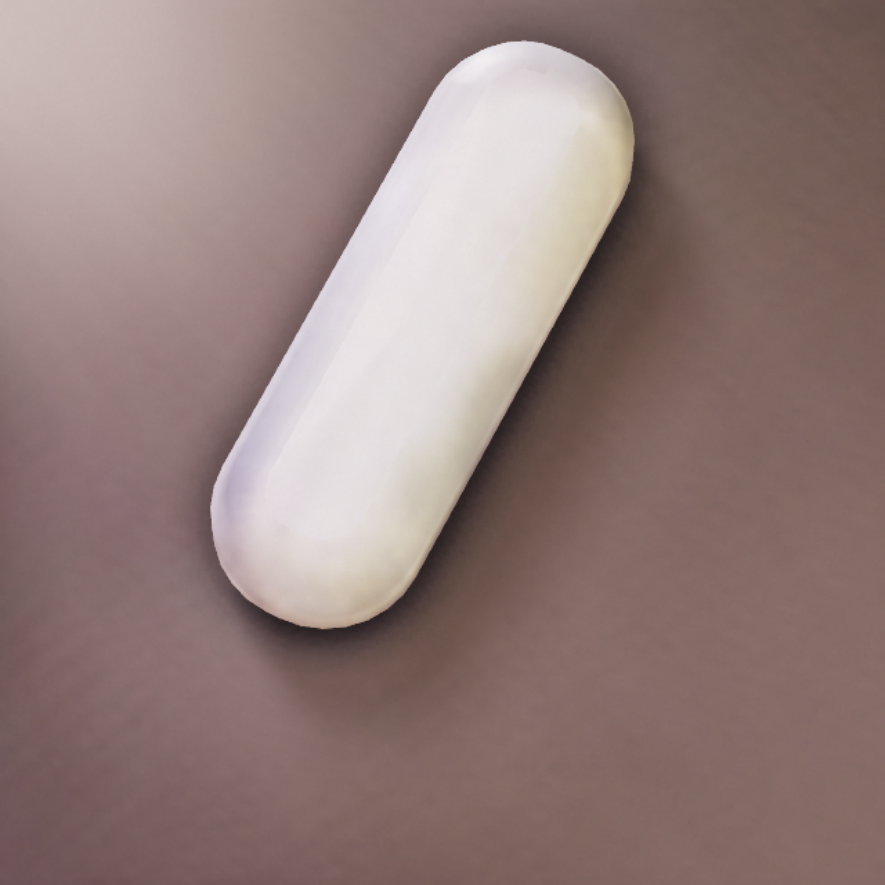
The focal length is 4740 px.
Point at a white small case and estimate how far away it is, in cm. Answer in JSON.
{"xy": [404, 361], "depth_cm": 49.7}
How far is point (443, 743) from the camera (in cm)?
50.0
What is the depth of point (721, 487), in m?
0.508
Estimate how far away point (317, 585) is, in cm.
49.1
